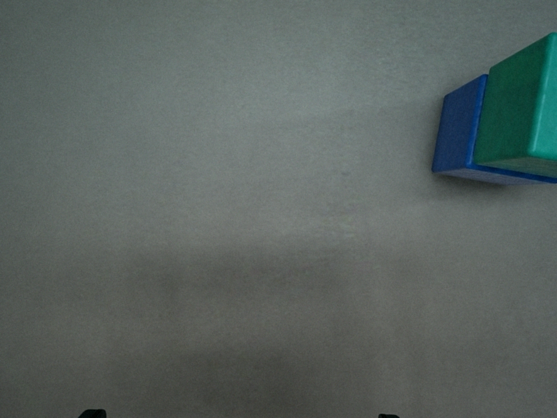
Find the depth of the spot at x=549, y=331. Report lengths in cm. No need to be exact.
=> 28 cm.
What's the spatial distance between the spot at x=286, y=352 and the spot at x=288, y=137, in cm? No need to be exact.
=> 13 cm.
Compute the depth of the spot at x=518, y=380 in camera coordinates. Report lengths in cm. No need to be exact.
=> 28 cm.
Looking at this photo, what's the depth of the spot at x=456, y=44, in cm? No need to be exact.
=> 28 cm.
